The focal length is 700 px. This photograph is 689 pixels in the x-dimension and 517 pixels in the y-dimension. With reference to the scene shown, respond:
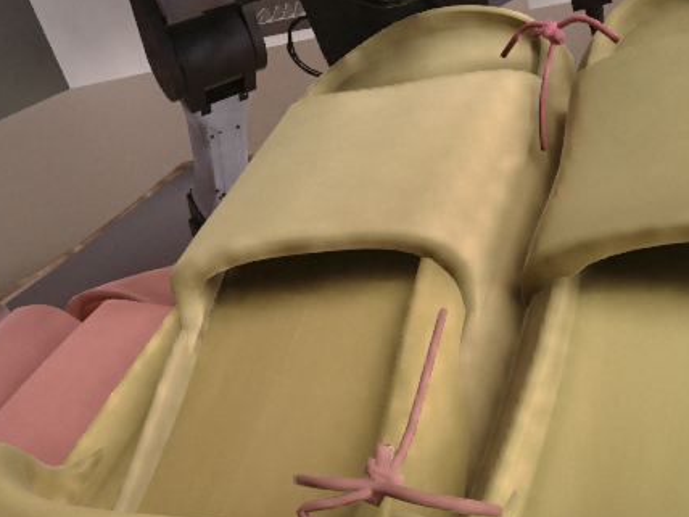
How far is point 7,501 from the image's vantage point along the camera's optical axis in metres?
0.10

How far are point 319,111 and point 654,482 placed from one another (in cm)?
13.8

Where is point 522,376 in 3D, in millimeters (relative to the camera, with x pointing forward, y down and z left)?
(129, 22, -33)

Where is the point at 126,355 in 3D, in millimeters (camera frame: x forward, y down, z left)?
(287, 39, 87)

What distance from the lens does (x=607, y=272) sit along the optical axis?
0.478ft

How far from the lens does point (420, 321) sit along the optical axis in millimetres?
140

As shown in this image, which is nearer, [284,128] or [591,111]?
[591,111]

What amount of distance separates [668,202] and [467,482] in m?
0.06

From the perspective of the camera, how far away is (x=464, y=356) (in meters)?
0.14

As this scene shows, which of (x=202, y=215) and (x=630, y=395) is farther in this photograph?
(x=202, y=215)

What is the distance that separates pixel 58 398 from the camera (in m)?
0.28

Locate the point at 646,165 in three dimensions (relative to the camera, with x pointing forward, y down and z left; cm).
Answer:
(13.8, -1.9, -6.1)

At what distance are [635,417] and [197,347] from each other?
106mm

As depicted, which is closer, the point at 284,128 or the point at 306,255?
the point at 306,255

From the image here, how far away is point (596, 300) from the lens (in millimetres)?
142

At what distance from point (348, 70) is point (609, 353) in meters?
0.15

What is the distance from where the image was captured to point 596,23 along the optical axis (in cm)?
18.2

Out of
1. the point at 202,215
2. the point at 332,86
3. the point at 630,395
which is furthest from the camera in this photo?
the point at 202,215

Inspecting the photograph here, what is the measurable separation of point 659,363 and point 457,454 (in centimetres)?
4.1

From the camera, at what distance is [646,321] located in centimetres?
13.5

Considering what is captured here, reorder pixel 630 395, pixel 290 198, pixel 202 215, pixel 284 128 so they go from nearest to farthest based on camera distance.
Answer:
pixel 630 395 → pixel 290 198 → pixel 284 128 → pixel 202 215

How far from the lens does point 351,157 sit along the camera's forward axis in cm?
18.0

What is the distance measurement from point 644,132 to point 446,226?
0.153 ft
